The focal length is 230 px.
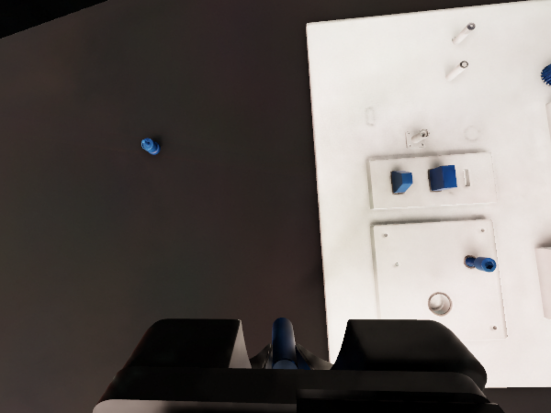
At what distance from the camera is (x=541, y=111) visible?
0.809 ft

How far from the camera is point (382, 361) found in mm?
39

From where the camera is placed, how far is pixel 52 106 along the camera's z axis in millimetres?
254

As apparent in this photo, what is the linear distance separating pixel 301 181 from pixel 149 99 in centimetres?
19.8

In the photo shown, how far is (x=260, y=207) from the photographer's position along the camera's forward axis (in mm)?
245

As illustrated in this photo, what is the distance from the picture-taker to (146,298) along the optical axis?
0.235m

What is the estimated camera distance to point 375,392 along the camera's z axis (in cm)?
3.4

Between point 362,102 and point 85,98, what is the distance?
1.025ft

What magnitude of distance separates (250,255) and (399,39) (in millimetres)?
280

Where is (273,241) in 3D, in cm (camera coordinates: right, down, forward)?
(-0.3, 3.8, 24.1)

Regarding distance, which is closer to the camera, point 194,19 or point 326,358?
point 326,358

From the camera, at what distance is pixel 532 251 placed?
23.4cm

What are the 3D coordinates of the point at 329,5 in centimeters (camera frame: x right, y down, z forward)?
(6.0, -22.7, 26.6)

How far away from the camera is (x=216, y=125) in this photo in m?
0.253

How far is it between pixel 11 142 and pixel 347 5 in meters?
0.418

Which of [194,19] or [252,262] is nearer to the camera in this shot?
[252,262]
